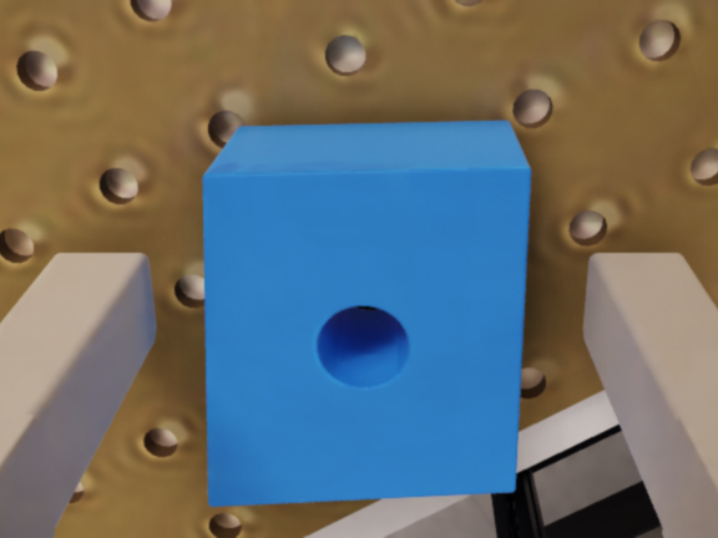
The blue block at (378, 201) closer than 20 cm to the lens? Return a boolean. true
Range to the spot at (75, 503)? ~20.8 cm
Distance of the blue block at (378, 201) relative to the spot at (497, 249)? ~2.1 cm
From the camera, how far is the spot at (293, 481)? ~16.3 cm
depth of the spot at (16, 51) ~17.0 cm
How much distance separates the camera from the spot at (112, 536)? ~21.1 cm
